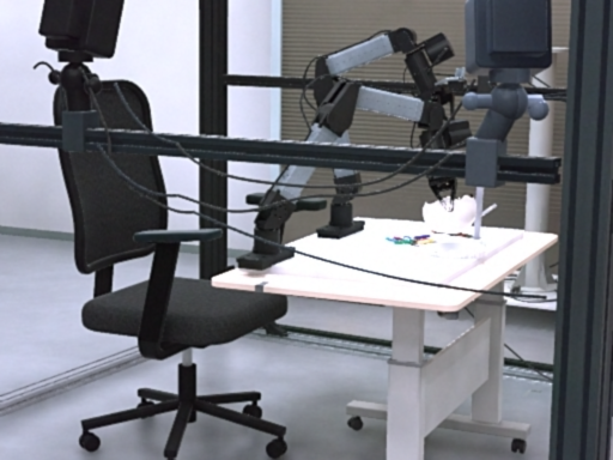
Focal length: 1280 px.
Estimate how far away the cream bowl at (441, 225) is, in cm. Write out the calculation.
True span ≈ 13.0 cm
Opposite edges: (424, 219), (476, 212)
Span in the image = sqrt((476 - 424)^2 + (219 - 212)^2) = 52 px
Depth = focal length * true span / span in the image = 1280 * 13.0 / 52 = 320.0 cm
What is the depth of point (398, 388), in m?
2.97
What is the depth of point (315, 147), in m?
2.23
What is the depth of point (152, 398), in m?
3.83
